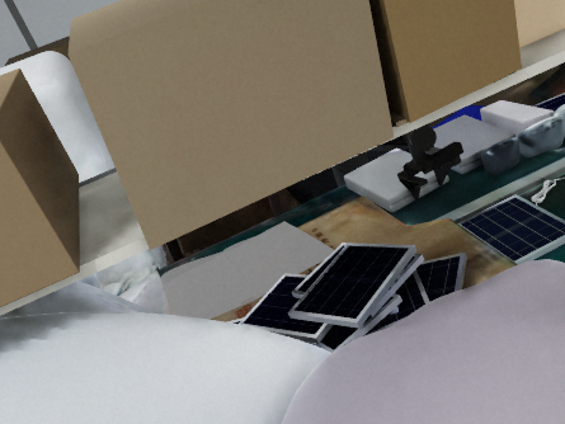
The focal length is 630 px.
Of the black solar panel seen at (x=335, y=290) and the white rectangular slab seen at (x=382, y=193), which lies nearer to the camera? Reply in plain English.
The black solar panel is in front.
Find the distance between the point at (x=57, y=113) and the camera. Reply in plain English.
Close to 1.514 meters.
From the viewpoint of this shot, is the point at (x=194, y=141) under 0.62 meters away?
nope
